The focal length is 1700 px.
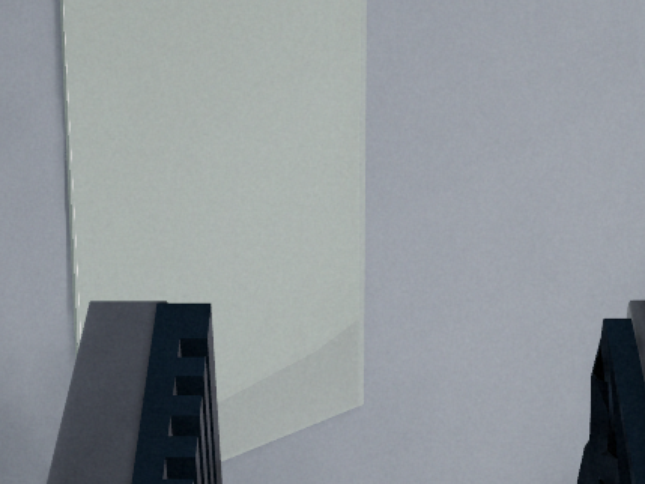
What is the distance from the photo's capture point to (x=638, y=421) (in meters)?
0.117

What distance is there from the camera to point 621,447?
0.116 meters

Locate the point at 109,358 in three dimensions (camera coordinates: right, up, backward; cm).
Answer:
(-1.5, -0.8, -12.1)

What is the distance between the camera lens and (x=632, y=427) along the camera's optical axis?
0.381 feet

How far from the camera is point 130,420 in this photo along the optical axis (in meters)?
0.116

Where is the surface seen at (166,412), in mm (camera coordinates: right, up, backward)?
(-11, -12, -117)

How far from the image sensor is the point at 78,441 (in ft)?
0.377

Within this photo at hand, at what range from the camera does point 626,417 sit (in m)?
0.117

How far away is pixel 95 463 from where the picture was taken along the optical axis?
11.3cm

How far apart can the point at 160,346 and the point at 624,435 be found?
0.109ft

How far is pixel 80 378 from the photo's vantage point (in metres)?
0.120

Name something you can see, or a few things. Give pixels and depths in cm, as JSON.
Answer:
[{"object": "divider", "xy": [191, 102], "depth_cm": 18.4}]
